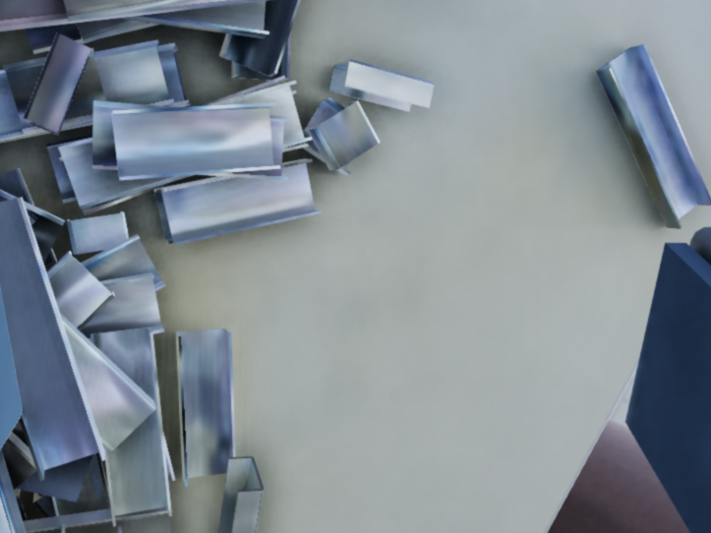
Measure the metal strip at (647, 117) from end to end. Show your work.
Physical size ≈ 5.0 cm
Edge pixels: (619, 55), (689, 210)
Size in the image = √((689 - 619)² + (210 - 55)²) = 170 px
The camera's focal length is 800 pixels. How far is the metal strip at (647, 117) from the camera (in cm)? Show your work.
Distance = focal length · physical size / size in the image = 800 · 5.0 / 170 = 23.5 cm
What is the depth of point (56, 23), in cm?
15.6
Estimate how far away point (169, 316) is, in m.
0.19
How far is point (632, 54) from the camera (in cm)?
21.7
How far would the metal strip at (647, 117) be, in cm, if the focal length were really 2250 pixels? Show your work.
Distance = focal length · physical size / size in the image = 2250 · 5.0 / 170 = 66.2 cm
